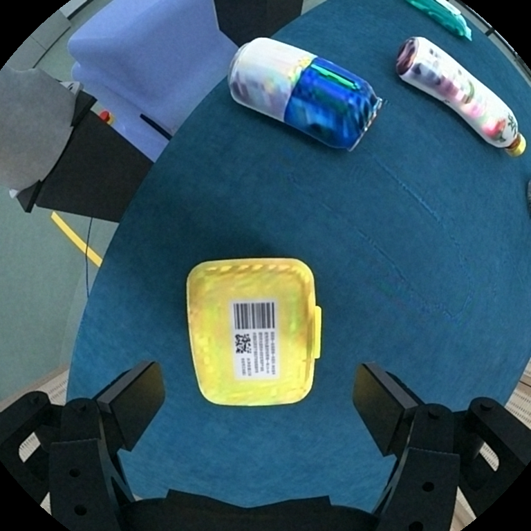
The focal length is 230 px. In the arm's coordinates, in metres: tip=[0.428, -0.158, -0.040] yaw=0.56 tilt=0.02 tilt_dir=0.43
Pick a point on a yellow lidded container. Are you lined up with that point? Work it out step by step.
Yellow lidded container: pixel (233, 346)
Going straight down, the gripper lands at: (258, 357)
Offset right in the image: about -0.014 m
Offset up in the image: about 0.006 m
Image right, in the arm's axes = (cos(yaw), sin(yaw)) = (cos(0.56), sin(0.56)) = (0.847, 0.531)
Image up, in the arm's axes = (-sin(yaw), cos(yaw)) = (-0.531, 0.847)
Move = offset right * image right + offset up * image up = -0.014 * (0.847, 0.531) + 0.006 * (-0.531, 0.847) = (-0.015, -0.002) m
Goal = tip + move = (0.428, -0.158) + (-0.015, -0.002) = (0.413, -0.160) m
Distance to move = sqrt((-0.015)^2 + (-0.002)^2) = 0.015 m
Lined up (within 0.02 m)? 0.015 < 0.02, so yes
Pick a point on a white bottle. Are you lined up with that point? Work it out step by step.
White bottle: pixel (411, 58)
Going straight down, the gripper lands at: (258, 357)
Offset right in the image: about 0.158 m
Offset up in the image: about 0.266 m
Image right, in the arm's axes = (cos(yaw), sin(yaw)) = (cos(0.56), sin(0.56)) = (0.847, 0.531)
Image up, in the arm's axes = (-sin(yaw), cos(yaw)) = (-0.531, 0.847)
Move = offset right * image right + offset up * image up = 0.158 * (0.847, 0.531) + 0.266 * (-0.531, 0.847) = (-0.007, 0.309) m
Goal = tip + move = (0.428, -0.158) + (-0.007, 0.309) = (0.421, 0.151) m
Distance to move = sqrt((-0.007)^2 + 0.309^2) = 0.309 m
Lined up (within 0.02 m)? 0.309 >= 0.02, so no
